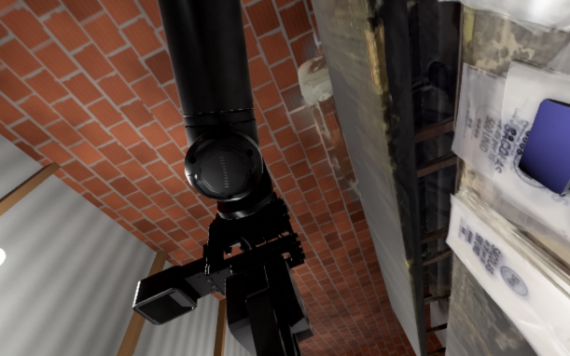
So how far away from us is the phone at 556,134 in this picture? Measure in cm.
Approx. 33.8 centimeters
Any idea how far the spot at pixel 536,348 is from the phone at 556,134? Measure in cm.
Approx. 57.2 centimeters
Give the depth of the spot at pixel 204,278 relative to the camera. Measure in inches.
Approx. 9.5 inches
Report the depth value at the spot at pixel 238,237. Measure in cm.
Approx. 27.8 centimeters
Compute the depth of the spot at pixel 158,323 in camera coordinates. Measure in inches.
Approx. 9.5 inches
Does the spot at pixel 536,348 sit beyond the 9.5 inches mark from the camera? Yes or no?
Yes
